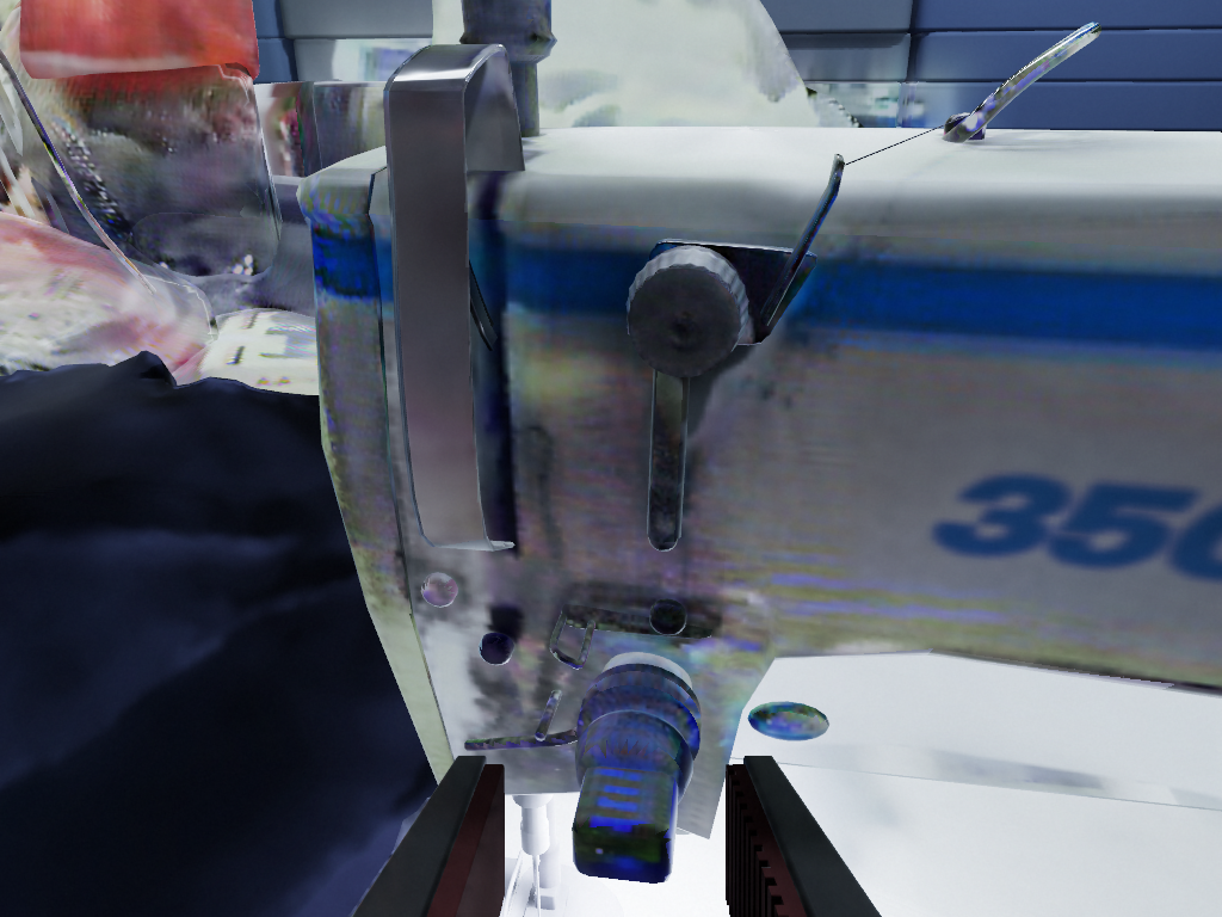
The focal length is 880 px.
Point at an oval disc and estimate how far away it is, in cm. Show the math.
Position in the image: (776, 720)
Opposite edges: (748, 715), (829, 727)
Apparent span = √((829 - 748)² + (727 - 715)²) = 82 px
Real span ≈ 1.7 cm
Distance from the camera = focal length × real span / apparent span = 880 × 1.7 / 82 = 18.2 cm
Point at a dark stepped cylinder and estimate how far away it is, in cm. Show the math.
Position in the image: (631, 801)
Opposite edges: (574, 819), (676, 830)
Apparent span = √((676 - 574)² + (830 - 819)²) = 103 px
Real span ≈ 1.7 cm
Distance from the camera = focal length × real span / apparent span = 880 × 1.7 / 103 = 14.5 cm
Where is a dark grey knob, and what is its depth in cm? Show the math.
Position in the image: (693, 337)
Opposite edges: (687, 249), (687, 377)
Apparent span = 377 - 249 = 128 px
Real span ≈ 1.8 cm
Distance from the camera = focal length × real span / apparent span = 880 × 1.8 / 128 = 12.4 cm
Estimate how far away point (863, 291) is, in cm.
14.1
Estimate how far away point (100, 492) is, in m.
0.346
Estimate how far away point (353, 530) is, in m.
0.177
